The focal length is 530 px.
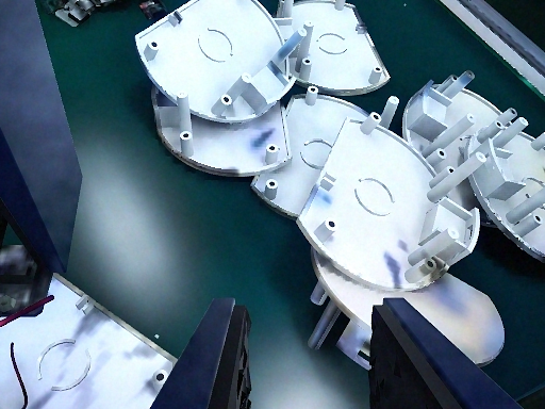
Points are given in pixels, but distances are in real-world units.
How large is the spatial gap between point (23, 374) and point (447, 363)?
17.9 centimetres

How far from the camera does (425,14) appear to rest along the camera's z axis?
13.98 inches

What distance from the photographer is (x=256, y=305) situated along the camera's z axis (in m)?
0.225

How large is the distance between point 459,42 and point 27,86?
0.314 metres

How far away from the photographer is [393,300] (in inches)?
3.52

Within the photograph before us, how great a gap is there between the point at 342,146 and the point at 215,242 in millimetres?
71

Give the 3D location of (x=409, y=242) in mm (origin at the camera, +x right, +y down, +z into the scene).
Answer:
(57, 16, 220)

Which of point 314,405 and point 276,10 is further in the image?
point 276,10

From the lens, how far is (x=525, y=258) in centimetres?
25.4

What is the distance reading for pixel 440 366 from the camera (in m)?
0.062

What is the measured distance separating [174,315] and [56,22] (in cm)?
19.6

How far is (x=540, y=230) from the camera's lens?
0.248 meters

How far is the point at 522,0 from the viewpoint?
1.286 ft

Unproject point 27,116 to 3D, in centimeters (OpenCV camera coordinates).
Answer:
(-4.0, -1.4, 8.7)

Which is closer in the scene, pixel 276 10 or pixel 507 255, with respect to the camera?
pixel 507 255

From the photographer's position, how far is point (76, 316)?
0.689 ft

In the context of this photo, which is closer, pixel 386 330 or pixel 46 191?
pixel 386 330
